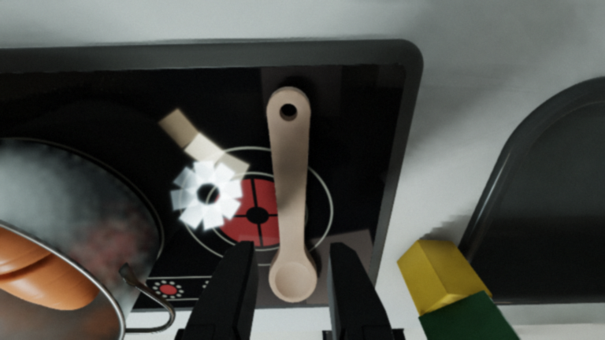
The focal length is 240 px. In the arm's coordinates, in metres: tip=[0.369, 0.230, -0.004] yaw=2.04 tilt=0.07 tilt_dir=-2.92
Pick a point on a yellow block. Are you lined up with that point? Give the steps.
Yellow block: pixel (436, 275)
Where the gripper would land: (293, 222)
Offset right in the image ≈ 0.083 m
Offset up in the image ≈ -0.029 m
Image right, in the arm's axes = (cos(yaw), sin(yaw)) = (cos(2.04), sin(2.04)) = (-0.452, 0.892)
Image up, in the arm's axes = (-sin(yaw), cos(yaw)) = (-0.892, -0.452)
Move = offset right × image right + offset up × image up = 0.083 × (-0.452, 0.892) + (-0.029) × (-0.892, -0.452) = (-0.012, 0.087) m
Target = tip + move = (0.369, 0.230) + (-0.012, 0.087) = (0.357, 0.317) m
Distance to move = √((-0.012)² + 0.087²) = 0.088 m
Lined up (within 0.02 m)? 0.088 ≥ 0.02, so no
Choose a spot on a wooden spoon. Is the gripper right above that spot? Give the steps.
Wooden spoon: pixel (290, 276)
Where the gripper would land: (293, 222)
Offset right in the image ≈ -0.003 m
Offset up in the image ≈ -0.055 m
Image right, in the arm's axes = (cos(yaw), sin(yaw)) = (cos(2.04), sin(2.04)) = (-0.452, 0.892)
Image up, in the arm's axes = (-sin(yaw), cos(yaw)) = (-0.892, -0.452)
Move = offset right × image right + offset up × image up = -0.003 × (-0.452, 0.892) + (-0.055) × (-0.892, -0.452) = (0.050, 0.022) m
Target = tip + move = (0.369, 0.230) + (0.050, 0.022) = (0.419, 0.252) m
Distance to move = √(0.050² + 0.022²) = 0.055 m
Lined up (within 0.02 m)? 0.055 ≥ 0.02, so no
